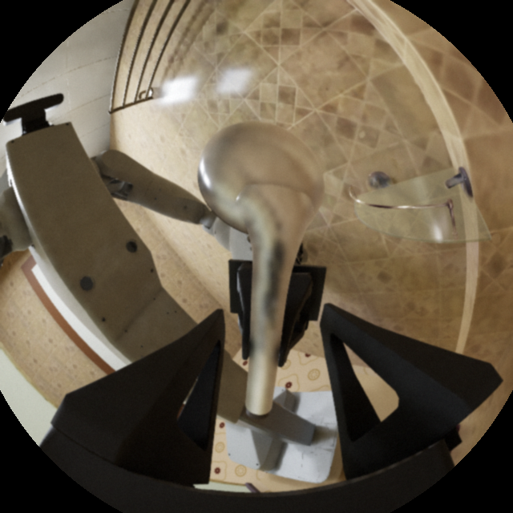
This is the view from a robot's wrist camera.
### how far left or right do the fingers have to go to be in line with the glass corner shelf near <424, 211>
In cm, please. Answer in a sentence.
Laterally, the glass corner shelf near <424, 211> lies away from the gripper tips by 25.2 cm right.

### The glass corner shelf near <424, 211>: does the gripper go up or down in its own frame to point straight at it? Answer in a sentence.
To aim directly at the glass corner shelf near <424, 211>, the end effector must shift, in its own frame, up.

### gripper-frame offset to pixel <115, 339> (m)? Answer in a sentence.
The fingertips will meet pixel <115, 339> after a gripper-frame move of 0.279 m left, 0.200 m down and 0.134 m forward.

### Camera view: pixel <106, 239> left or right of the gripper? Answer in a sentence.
With respect to the fingers, pixel <106, 239> is located on the left.

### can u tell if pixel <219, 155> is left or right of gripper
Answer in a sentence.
Relative to my fingers, pixel <219, 155> is on my left.

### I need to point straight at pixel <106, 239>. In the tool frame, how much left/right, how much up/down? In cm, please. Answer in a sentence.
The in-plane displacement from the gripper axis to pixel <106, 239> amounts to 28.7 cm left and 2.5 cm down.

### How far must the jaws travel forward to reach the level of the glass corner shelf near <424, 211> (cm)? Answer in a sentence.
The axial distance from the jaws to the glass corner shelf near <424, 211> is 16.3 cm.

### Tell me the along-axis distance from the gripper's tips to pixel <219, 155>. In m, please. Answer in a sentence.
For the fingertips to be even with pixel <219, 155>, the arm must advance 0.047 m.

